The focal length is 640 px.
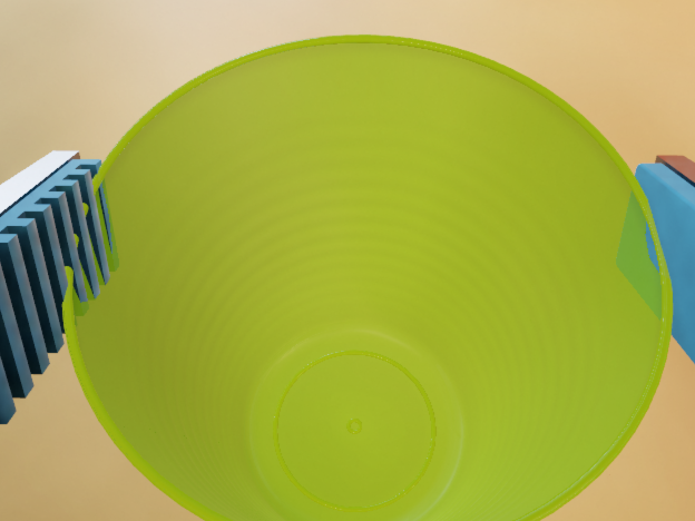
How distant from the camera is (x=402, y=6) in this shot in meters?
0.336

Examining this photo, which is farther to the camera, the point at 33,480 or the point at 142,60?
the point at 142,60

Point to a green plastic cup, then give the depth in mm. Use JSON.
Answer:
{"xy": [429, 342], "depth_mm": 156}

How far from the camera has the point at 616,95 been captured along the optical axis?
30.1 cm

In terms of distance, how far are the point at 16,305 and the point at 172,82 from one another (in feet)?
0.865

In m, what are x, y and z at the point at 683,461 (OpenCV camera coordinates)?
(0.113, 0.068, 0.215)

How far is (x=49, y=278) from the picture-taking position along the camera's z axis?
73mm

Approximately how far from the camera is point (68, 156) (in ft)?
0.280

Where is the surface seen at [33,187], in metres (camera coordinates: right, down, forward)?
(-0.037, -0.009, 0.075)

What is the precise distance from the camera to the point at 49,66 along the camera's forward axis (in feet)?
1.033

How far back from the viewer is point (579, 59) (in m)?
0.314

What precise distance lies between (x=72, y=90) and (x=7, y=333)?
10.92 inches

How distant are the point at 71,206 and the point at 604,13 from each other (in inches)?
12.86

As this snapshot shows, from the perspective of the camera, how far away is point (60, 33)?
327 mm

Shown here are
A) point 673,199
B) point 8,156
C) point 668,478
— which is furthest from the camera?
point 8,156

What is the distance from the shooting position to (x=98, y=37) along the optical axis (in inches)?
12.81

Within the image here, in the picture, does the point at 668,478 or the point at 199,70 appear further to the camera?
the point at 199,70
